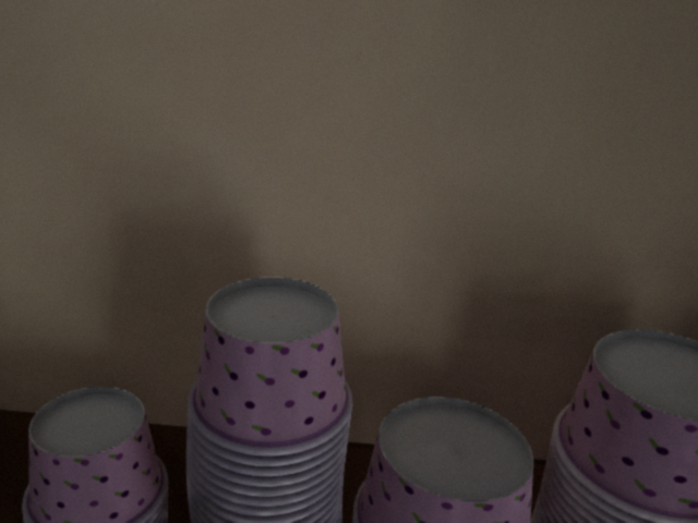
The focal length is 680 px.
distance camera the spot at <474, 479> roughly 404 millimeters
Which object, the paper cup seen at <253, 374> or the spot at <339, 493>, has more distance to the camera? the spot at <339, 493>
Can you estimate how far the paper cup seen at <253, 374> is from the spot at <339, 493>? roughly 118 millimeters
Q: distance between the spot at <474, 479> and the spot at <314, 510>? roughly 96 millimeters
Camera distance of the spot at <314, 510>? roughly 393 millimeters
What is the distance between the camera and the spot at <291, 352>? roughly 353 millimeters
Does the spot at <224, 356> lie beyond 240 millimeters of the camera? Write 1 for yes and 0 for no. 1
